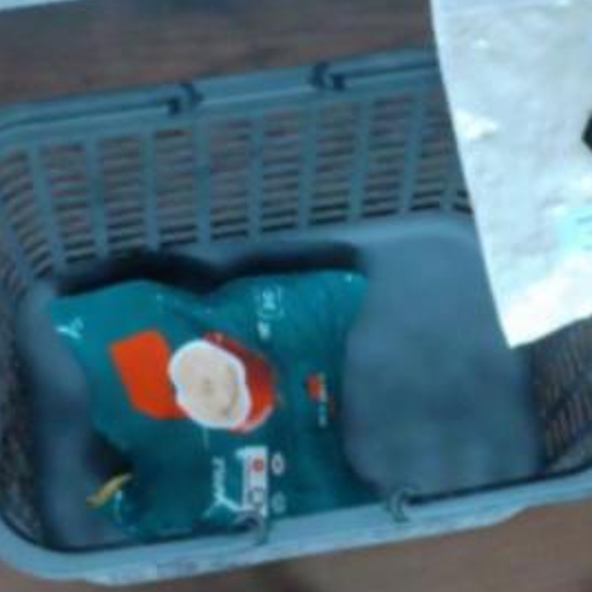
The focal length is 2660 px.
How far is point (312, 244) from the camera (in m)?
1.904
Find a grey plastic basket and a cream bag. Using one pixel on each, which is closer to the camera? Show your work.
Grey plastic basket: at (482, 423), depth: about 187.4 cm
Cream bag: at (588, 58), depth: about 157.5 cm
Compare the depths: 157.5 < 187.4
Closer: cream bag
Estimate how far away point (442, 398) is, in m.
1.878
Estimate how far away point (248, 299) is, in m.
1.816
